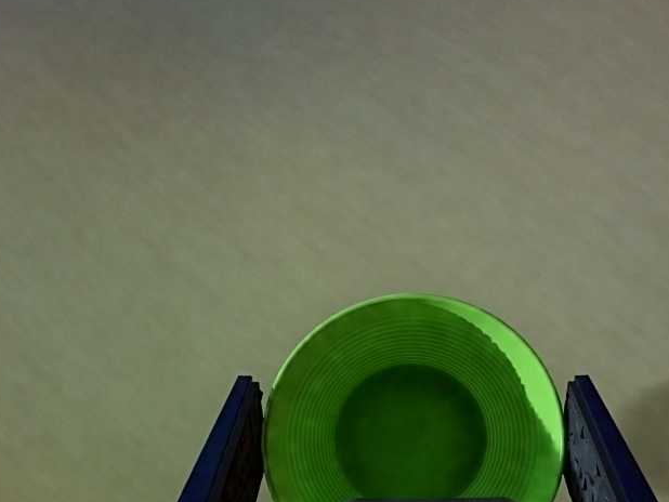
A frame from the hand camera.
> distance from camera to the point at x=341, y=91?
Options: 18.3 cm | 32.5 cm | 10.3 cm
32.5 cm
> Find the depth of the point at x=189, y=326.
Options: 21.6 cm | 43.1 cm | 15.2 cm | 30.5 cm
30.5 cm
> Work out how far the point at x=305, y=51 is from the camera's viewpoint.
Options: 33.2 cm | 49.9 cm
33.2 cm
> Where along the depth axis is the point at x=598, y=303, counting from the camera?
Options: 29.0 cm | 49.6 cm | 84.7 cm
29.0 cm
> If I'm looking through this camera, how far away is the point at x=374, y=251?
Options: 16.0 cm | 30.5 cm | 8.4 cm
30.5 cm
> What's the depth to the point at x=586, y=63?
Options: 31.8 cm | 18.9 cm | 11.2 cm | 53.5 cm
31.8 cm
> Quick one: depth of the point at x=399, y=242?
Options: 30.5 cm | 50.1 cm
30.5 cm
